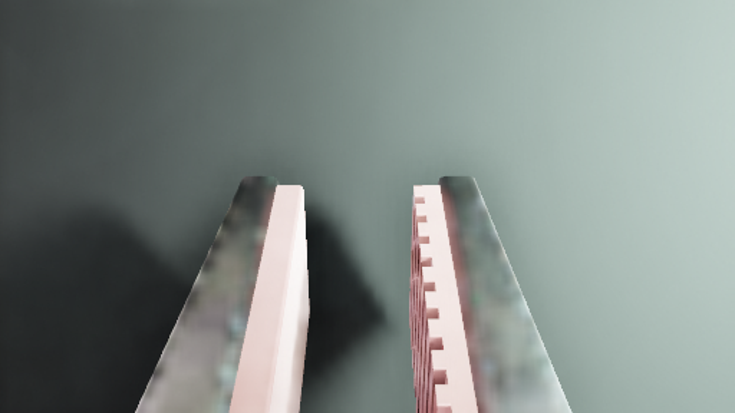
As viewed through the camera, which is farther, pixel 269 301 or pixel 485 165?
pixel 485 165

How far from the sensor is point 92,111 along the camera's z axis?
0.112 m

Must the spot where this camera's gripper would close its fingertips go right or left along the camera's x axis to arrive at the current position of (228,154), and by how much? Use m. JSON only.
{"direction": "left", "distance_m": 0.019}

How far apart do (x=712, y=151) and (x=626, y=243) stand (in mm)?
18

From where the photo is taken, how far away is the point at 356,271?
4.34 inches

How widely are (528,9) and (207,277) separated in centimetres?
6.1

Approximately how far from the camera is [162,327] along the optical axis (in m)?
0.112

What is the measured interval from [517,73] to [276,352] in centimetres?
6.0

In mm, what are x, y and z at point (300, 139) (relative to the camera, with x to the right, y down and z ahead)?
(-10, -10, 109)

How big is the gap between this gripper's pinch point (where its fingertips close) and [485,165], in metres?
0.027

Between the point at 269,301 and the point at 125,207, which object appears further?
the point at 125,207

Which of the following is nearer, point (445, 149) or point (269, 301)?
point (269, 301)

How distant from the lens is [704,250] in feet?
0.357

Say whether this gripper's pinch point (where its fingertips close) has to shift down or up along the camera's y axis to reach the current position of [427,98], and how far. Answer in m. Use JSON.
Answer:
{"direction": "up", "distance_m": 0.022}

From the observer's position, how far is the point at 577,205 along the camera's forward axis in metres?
0.108

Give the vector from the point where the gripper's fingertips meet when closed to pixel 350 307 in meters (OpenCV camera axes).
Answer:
(-0.001, 0.008, 0.019)

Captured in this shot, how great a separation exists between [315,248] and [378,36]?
32 millimetres

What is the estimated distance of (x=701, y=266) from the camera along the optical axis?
10.9 centimetres

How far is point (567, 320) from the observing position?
0.360 ft

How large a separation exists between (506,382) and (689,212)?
62 mm

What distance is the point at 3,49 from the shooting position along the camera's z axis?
4.46 inches

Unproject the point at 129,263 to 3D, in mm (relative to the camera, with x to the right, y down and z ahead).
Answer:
(-35, 8, 112)

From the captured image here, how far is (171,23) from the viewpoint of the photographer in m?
0.109

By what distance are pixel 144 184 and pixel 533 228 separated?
0.057 meters

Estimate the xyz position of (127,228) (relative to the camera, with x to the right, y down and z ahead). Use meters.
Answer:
(-0.035, 0.003, 0.112)
